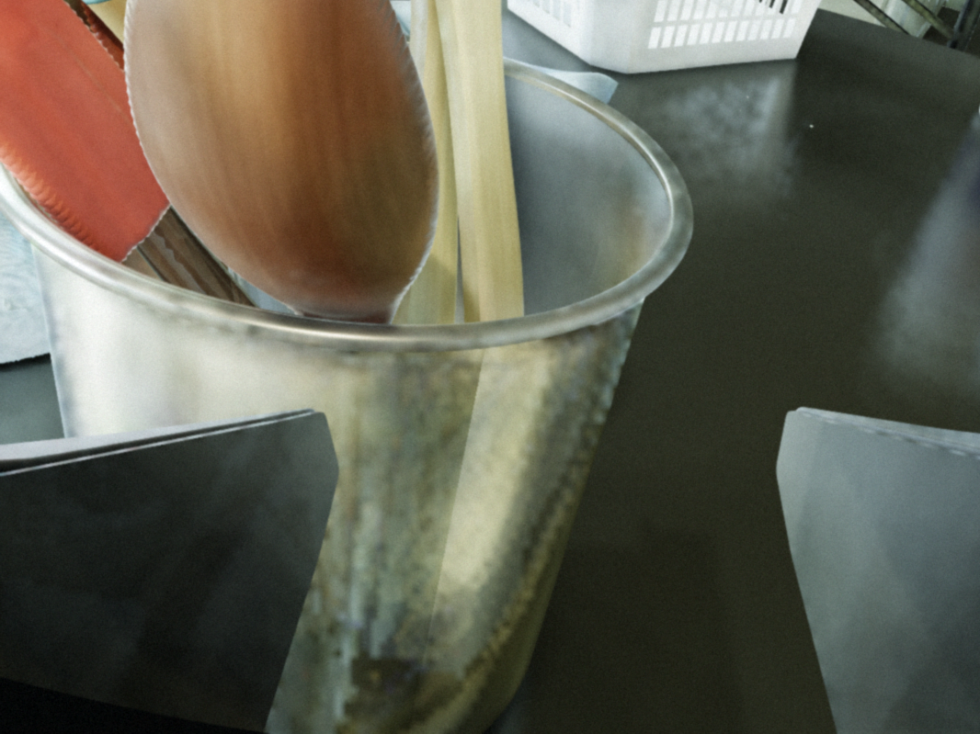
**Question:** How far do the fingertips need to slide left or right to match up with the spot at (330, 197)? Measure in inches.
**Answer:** Probably 1.2 inches left.

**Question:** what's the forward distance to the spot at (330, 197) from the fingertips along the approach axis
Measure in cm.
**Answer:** Estimated 2.6 centimetres.

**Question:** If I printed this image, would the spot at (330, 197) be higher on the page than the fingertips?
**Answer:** Yes.

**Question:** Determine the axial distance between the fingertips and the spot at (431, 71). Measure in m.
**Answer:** 0.147 metres or so.

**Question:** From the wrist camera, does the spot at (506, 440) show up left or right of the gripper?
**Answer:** From what I can see, left.

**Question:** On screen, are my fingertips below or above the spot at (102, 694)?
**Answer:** The fingertips appear above the spot at (102, 694) in the picture.

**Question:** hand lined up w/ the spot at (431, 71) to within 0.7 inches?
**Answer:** No

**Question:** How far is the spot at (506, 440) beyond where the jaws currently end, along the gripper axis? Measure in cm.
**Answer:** It's 4.5 centimetres.

